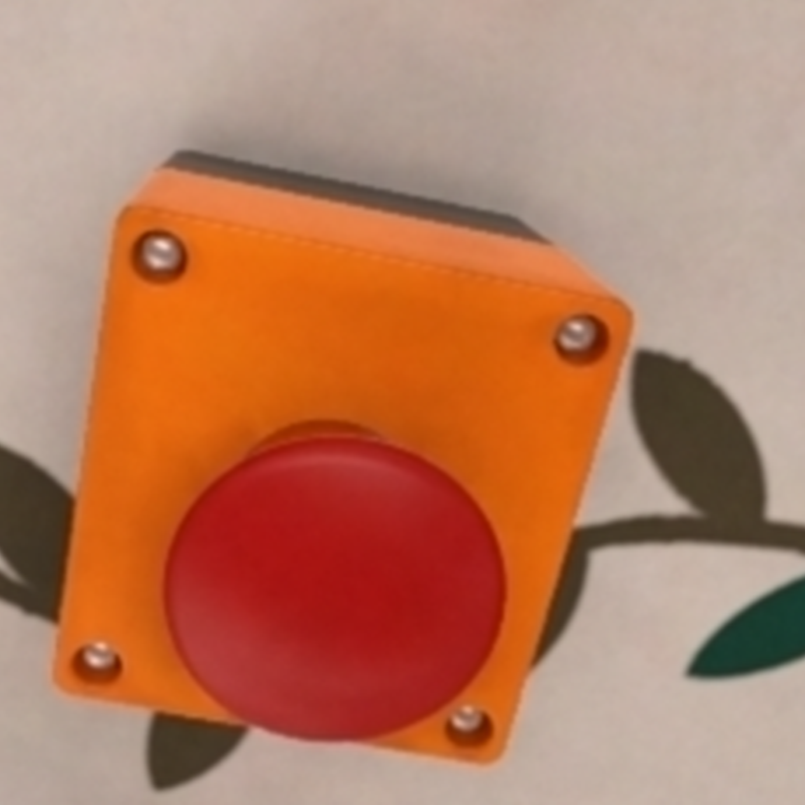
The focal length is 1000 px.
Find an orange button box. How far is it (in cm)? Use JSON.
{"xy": [225, 558], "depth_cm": 11.8}
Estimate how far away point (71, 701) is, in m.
0.229
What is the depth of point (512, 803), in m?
0.237
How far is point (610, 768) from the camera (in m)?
0.233
